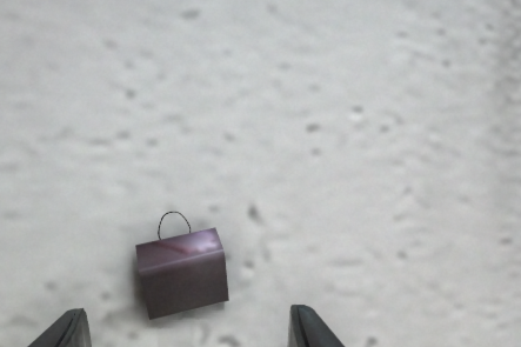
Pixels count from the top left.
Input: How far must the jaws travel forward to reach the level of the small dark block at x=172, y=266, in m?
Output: 0.016 metres.
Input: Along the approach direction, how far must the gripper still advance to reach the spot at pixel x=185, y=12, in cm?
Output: 5.4 centimetres.
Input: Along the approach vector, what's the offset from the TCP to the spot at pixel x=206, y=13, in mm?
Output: 55 millimetres.
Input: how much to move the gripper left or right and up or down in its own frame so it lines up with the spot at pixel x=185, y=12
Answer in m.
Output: Left by 0.001 metres, up by 0.051 metres.
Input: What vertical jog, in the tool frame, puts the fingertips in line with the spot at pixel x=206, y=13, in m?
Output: Up by 0.051 metres.
